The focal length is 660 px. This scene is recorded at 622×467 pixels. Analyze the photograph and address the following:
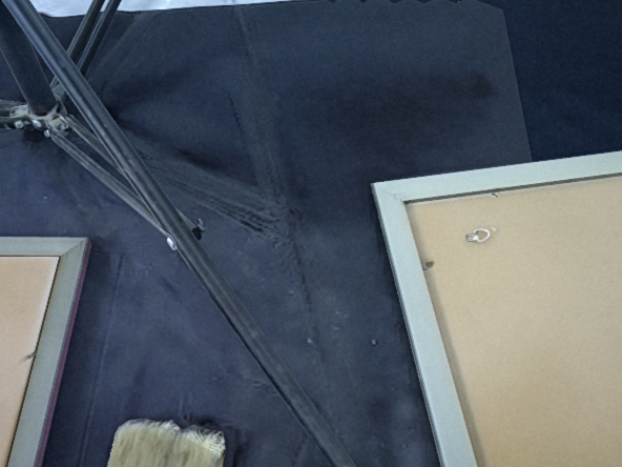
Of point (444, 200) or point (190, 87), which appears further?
point (190, 87)

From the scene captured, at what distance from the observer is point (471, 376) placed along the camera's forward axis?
505 mm

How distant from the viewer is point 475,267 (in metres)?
0.559

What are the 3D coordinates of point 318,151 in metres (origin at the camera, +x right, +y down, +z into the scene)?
(0.007, -0.079, 0.644)

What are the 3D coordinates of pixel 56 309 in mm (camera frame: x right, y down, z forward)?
(-208, 62, 532)

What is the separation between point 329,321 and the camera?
0.542 meters

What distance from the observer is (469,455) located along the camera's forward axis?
467 mm

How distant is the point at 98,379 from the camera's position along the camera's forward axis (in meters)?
0.514

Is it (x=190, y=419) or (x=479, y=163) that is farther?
(x=479, y=163)

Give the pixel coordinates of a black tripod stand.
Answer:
(15, 9)

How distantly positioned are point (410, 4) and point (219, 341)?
45.9cm

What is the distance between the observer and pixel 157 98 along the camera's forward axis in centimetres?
68.6

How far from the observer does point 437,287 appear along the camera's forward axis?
1.800ft

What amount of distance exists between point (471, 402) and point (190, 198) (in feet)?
1.003

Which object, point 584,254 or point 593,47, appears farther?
point 593,47

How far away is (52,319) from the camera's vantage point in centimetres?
52.7

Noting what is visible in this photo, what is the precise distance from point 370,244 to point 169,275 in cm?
17.7

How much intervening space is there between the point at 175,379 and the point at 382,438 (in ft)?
0.546
